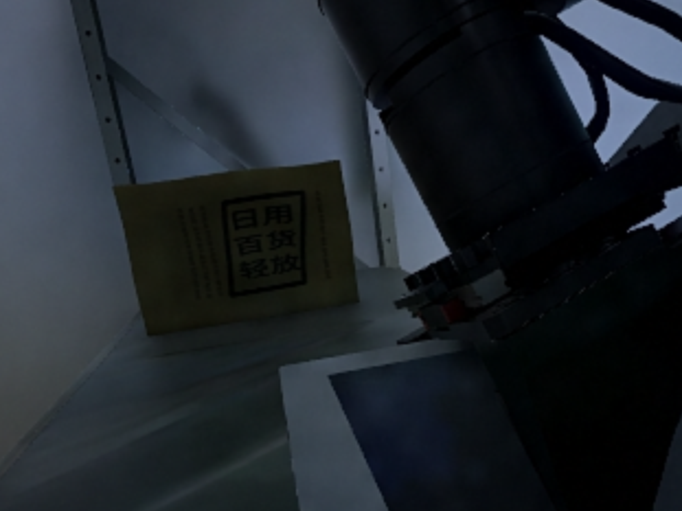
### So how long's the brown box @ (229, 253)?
~9.6 inches.

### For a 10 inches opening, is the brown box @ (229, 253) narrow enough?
Yes.

